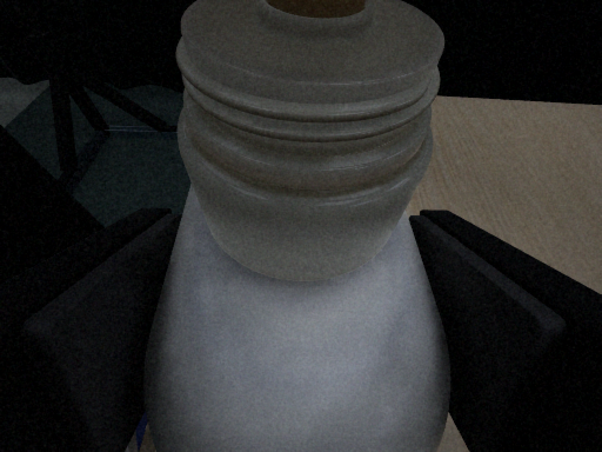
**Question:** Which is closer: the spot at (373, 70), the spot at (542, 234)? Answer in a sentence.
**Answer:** Checking the spot at (373, 70) against the spot at (542, 234), the one with less depth is the spot at (373, 70).

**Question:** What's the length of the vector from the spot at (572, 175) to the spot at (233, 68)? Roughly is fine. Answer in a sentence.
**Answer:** The actual distance between the spot at (572, 175) and the spot at (233, 68) is close to 18 inches.

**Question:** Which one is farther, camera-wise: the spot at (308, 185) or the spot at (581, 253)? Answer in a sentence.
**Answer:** In this photo, of the spot at (308, 185) and the spot at (581, 253), the more distant one is the spot at (581, 253).

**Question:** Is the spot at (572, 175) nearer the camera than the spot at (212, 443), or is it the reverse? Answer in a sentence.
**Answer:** Comparing the spot at (572, 175) with the spot at (212, 443), the nearer to the camera is the spot at (212, 443).

